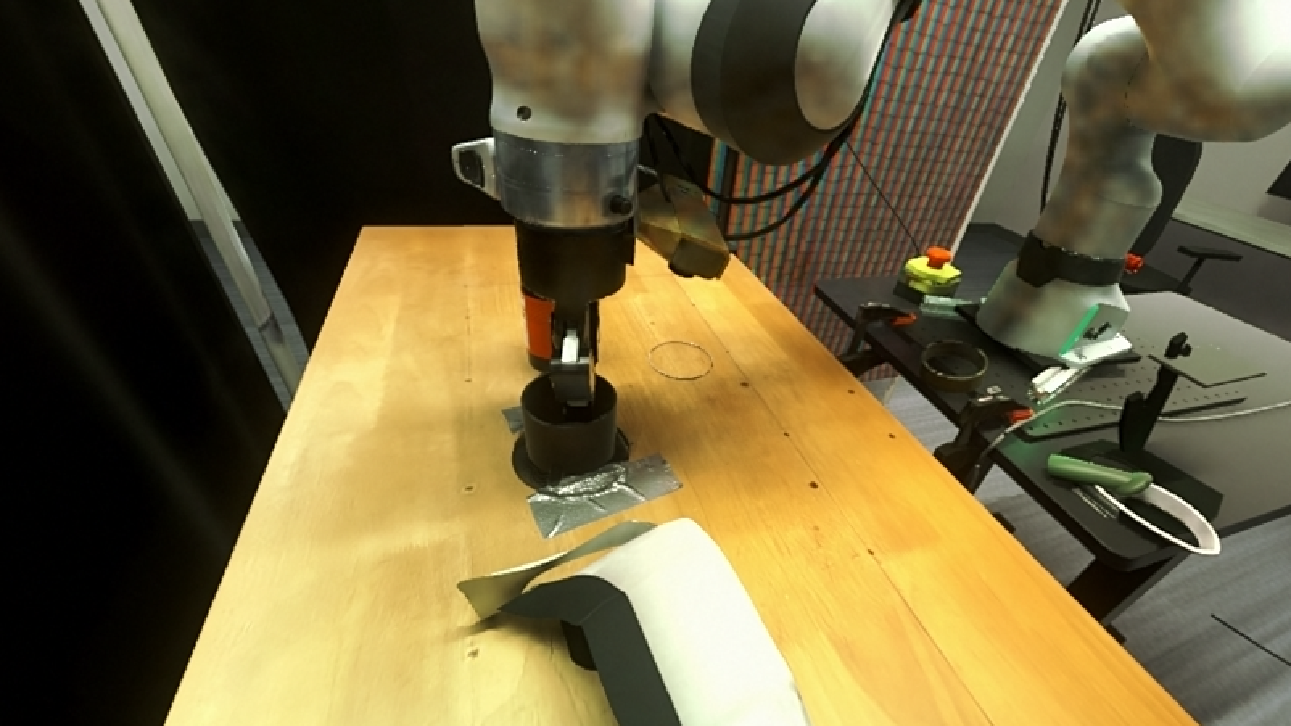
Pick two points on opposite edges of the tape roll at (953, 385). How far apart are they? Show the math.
Actual size ≈ 8.6 cm
Opposite edges: (919, 366), (987, 366)
Size in pixels = 987 - 919 = 68 px
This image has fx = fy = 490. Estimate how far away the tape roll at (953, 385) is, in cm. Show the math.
Distance from the camera = focal length · actual size / size in pixels = 490 · 8.6 / 68 = 62.0 cm
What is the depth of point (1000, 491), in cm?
173.9
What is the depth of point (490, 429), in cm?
46.8
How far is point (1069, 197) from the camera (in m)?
0.610
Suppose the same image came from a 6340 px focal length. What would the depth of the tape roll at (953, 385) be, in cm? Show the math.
Distance from the camera = focal length · actual size / size in pixels = 6340 · 8.6 / 68 = 801.8 cm
